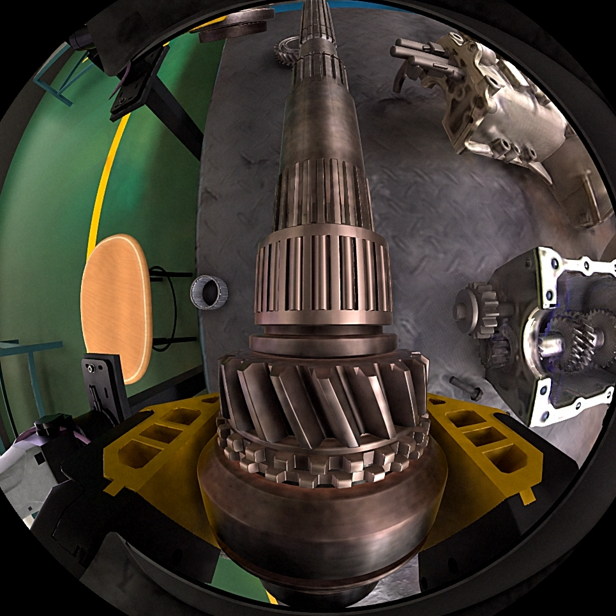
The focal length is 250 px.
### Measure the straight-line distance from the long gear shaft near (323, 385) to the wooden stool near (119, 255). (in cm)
Best guess: 74.9 cm.

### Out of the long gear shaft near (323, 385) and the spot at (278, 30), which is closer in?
The long gear shaft near (323, 385) sits closer.

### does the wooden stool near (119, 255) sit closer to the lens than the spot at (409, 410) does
No

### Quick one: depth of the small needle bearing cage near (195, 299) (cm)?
The small needle bearing cage near (195, 299) sits about 22.1 cm away.

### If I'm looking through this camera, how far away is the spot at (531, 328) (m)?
0.139 m.

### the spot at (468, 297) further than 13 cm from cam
Yes

